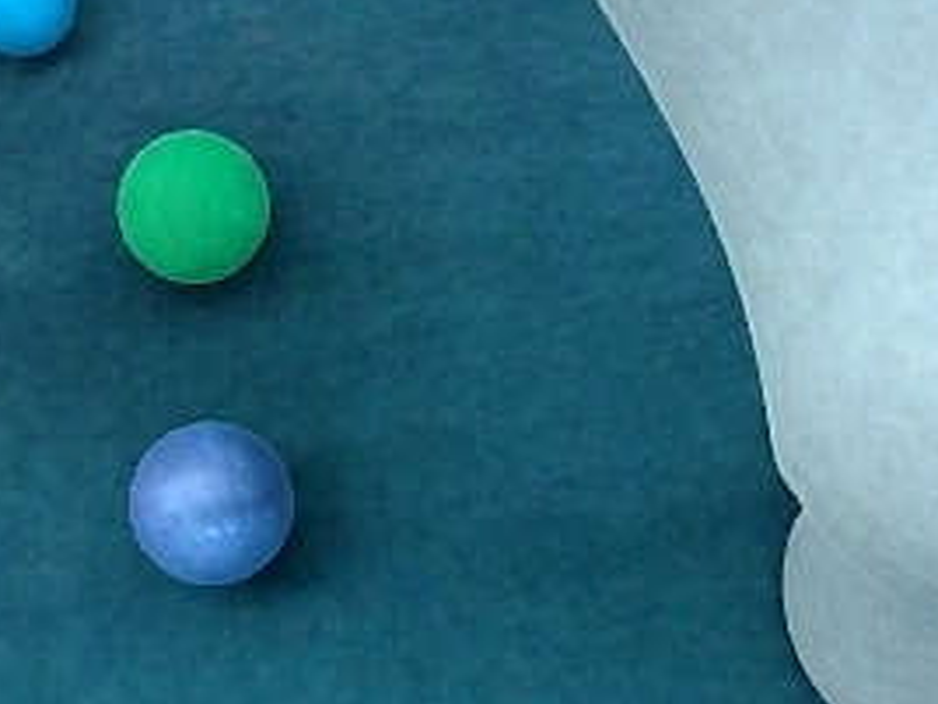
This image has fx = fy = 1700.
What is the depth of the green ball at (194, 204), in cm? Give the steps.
Physical span ≈ 6.2 cm
Edge pixels: (194, 130), (194, 283)
Apparent span = 283 − 130 = 153 px
Distance from the camera = focal length × physical span ÷ apparent span = 1700 × 6.2 ÷ 153 = 68.9 cm
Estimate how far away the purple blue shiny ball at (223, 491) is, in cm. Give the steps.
Physical span ≈ 6.1 cm
Edge pixels: (154, 561), (269, 446)
Apparent span = √((269 − 154)² + (561 − 446)²) = 163 px
Distance from the camera = focal length × physical span ÷ apparent span = 1700 × 6.1 ÷ 163 = 63.6 cm
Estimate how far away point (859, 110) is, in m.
0.240
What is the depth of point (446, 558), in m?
0.654
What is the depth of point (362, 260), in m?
0.718
